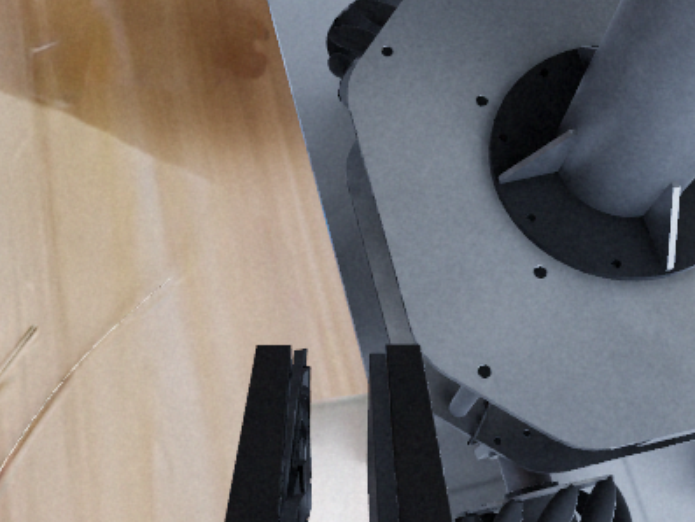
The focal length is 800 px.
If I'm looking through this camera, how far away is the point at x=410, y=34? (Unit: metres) ~0.832 m
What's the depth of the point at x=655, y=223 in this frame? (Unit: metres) ~0.725 m
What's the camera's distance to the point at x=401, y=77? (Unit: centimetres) ~81.2 cm
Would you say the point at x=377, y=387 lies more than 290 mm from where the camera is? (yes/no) no
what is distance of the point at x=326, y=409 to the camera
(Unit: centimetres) ~15.4 cm
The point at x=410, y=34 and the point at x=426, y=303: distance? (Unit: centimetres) ~29.3 cm
